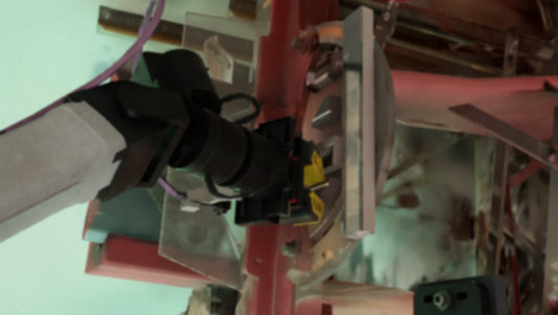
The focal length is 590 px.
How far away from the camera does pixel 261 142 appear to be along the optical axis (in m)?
0.530

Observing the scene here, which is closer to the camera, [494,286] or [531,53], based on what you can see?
[494,286]

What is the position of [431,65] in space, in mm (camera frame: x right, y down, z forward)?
(364, -219, 1386)

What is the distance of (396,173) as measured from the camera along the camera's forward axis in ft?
4.218

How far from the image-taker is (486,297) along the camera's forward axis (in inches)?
16.76

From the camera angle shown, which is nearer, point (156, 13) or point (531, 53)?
point (156, 13)

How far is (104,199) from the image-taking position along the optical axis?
44.8cm

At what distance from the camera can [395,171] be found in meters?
1.288

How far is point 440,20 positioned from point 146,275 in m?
0.908

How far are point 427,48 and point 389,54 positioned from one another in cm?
10.4

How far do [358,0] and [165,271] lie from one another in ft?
2.583

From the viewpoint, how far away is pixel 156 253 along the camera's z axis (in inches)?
29.51

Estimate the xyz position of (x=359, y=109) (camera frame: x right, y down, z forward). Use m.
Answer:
(0.083, -0.050, 0.607)

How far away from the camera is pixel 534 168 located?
1.155 metres

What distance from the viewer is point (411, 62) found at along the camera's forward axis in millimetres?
1369

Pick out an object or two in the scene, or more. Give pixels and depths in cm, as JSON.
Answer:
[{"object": "wedge offcut", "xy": [325, 113], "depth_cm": 66.2}, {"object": "long grey bar", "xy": [360, 122], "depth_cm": 60.0}]

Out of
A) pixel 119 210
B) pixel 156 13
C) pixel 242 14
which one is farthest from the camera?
pixel 242 14

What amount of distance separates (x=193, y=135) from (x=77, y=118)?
102mm
